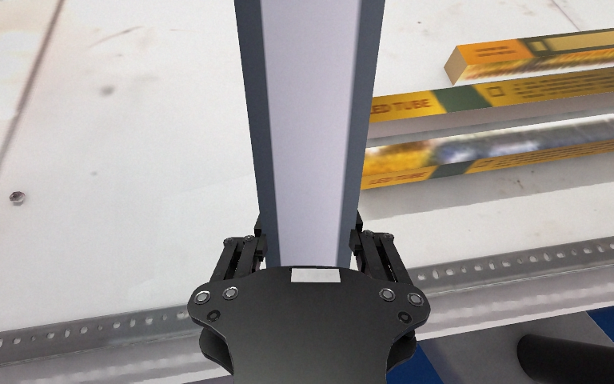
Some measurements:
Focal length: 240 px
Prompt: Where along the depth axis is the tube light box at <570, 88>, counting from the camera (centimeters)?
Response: Somewhere near 39.2 cm.

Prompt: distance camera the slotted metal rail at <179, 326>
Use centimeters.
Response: Maybe 29.8 cm.

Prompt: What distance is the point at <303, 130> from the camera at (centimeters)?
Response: The camera is 10.7 cm from the point at <303, 130>.

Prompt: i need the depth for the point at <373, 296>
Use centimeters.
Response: Estimated at 9.3 cm.

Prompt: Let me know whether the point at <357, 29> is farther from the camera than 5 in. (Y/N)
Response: N

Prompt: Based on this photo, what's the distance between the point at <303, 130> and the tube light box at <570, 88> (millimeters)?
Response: They're about 528 mm apart.

